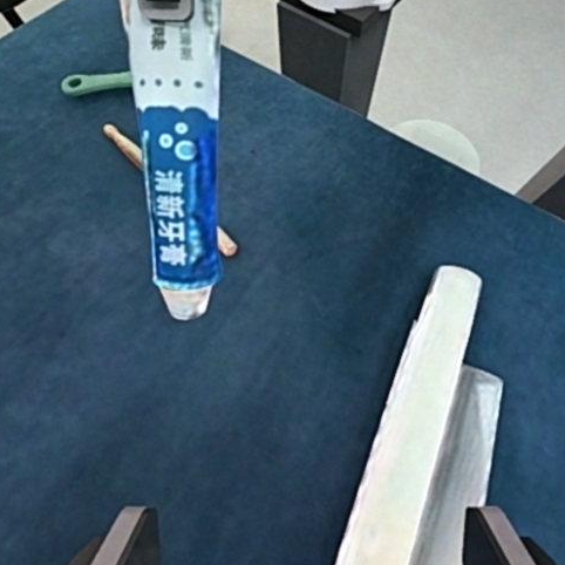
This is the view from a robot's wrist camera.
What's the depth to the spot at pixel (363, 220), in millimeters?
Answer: 371 millimeters
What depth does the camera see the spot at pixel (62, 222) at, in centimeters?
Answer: 39.0 centimeters
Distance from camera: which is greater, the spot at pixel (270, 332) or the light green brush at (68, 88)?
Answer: the light green brush at (68, 88)
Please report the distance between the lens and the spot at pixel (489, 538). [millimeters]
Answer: 81 millimeters
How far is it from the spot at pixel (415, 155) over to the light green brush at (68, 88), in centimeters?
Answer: 44.7 centimeters
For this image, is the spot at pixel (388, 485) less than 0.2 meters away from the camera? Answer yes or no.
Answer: no
